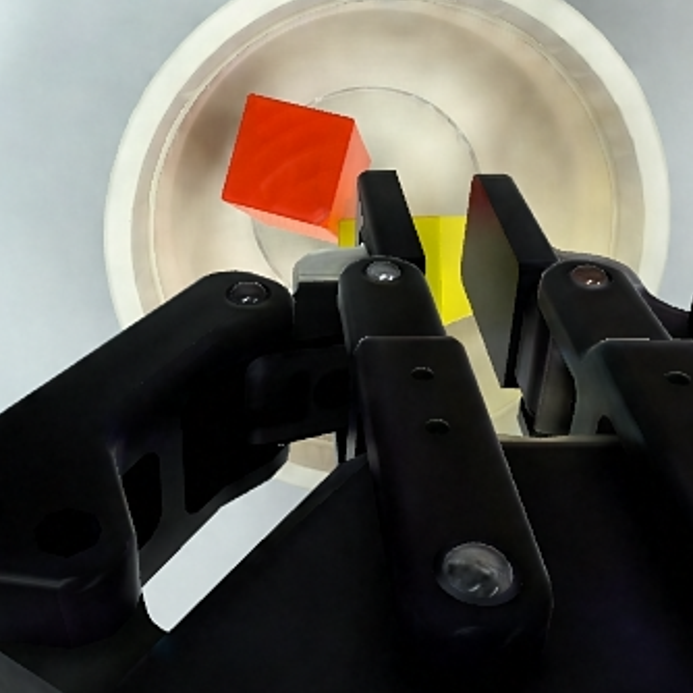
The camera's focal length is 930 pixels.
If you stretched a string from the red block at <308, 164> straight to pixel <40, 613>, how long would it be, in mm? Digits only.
169

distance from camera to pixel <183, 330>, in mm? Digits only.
111

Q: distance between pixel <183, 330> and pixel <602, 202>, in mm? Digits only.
191

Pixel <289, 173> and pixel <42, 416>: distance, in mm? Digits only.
149

